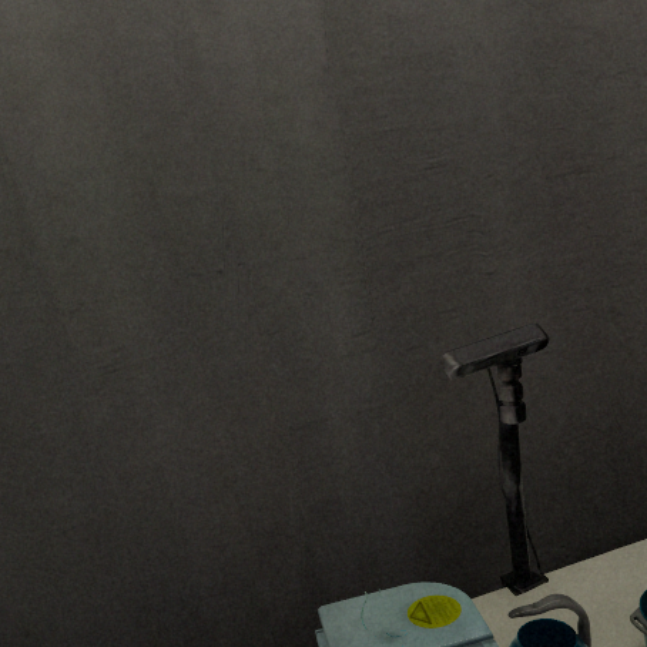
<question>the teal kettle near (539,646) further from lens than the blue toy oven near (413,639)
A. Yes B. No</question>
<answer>A</answer>
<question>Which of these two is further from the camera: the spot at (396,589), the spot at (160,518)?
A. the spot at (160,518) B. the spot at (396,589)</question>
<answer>A</answer>
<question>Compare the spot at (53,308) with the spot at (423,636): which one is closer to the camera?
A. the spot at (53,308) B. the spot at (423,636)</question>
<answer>B</answer>
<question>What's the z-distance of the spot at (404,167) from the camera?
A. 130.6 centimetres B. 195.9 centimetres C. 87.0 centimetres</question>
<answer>A</answer>
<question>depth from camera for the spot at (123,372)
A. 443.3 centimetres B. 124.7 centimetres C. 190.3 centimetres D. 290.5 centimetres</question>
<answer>B</answer>
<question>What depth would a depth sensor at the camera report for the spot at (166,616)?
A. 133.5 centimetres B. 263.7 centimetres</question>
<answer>A</answer>
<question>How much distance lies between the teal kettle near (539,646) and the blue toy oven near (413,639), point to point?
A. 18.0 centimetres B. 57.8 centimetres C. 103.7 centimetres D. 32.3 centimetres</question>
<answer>D</answer>
